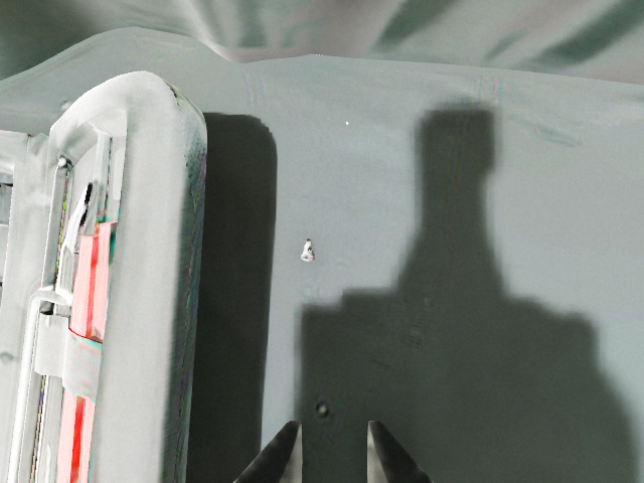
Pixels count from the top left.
Question: Camera distance of the silver hex key at pixel <28, 335>? Roughly is fine. Reply in plain English.
Answer: The camera is 16 cm from the silver hex key at pixel <28, 335>.

Question: Could you estimate how far the point at <243, 193> is from the camera? Roughly is fine. Reply in plain English.
Answer: Estimated at 17 cm.

Question: what is distance between the point at <355, 209> and the silver hex key at pixel <28, 335>
Roughly is fine. Reply in plain English.
Answer: The distance is about 14 cm.

Question: please estimate depth for the point at <20, 208>
Roughly is fine. Reply in plain English.
Answer: The point at <20, 208> sits about 17 cm away.

